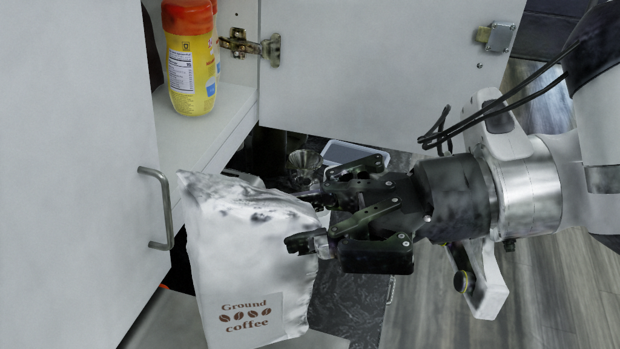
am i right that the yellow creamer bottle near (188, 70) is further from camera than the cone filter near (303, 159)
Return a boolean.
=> False
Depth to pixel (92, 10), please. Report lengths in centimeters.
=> 38.5
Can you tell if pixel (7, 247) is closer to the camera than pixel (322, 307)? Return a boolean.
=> True
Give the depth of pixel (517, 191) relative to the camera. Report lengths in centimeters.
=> 40.2
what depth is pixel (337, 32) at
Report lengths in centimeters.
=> 81.0
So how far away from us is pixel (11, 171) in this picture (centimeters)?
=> 34.0
